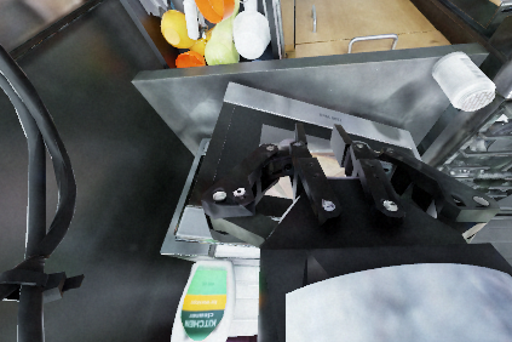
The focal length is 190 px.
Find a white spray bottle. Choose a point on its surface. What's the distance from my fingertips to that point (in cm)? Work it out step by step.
Where the fingertips would meet: at (317, 132), depth ≈ 17.3 cm
White spray bottle: at (194, 323), depth ≈ 33.6 cm
Ahead = object depth − fingertip depth = 33.6 − 17.3 = 16.3 cm
Right of the fingertips ≈ -18.7 cm
Down from the fingertips ≈ 31.9 cm
Straight-line distance = √(ahead² + right² + down²) = √(16.3² + (-18.7)² + 31.9²) = 40.4 cm
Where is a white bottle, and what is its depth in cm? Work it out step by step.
Pixel: (466, 74)
Edge pixels: (440, 59), (485, 106)
Apparent span = √((485 − 440)² + (106 − 59)²) = 65 px
True span ≈ 10.8 cm
Depth = focal length × true span ÷ apparent span = 190 × 10.8 ÷ 65 = 31.6 cm
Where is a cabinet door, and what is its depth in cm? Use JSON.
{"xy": [345, 4], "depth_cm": 60.4}
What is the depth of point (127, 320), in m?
0.391
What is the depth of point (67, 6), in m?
0.303
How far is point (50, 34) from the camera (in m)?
0.284
